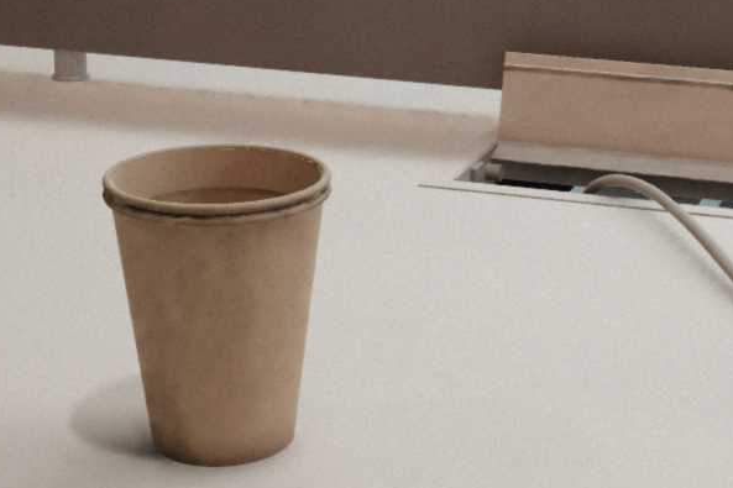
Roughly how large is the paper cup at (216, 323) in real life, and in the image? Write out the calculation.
Physical span: about 12.3 cm
Edges: (216, 143), (216, 466)
Apparent span = 466 - 143 = 323 px
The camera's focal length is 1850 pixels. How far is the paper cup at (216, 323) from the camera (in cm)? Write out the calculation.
Depth = focal length * physical span / apparent span = 1850 * 12.3 / 323 = 70.4 cm
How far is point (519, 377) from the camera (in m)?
0.766
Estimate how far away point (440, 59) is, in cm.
116.1
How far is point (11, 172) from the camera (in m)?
1.025
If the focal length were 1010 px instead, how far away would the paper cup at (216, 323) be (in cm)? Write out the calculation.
Depth = focal length * physical span / apparent span = 1010 * 12.3 / 323 = 38.5 cm
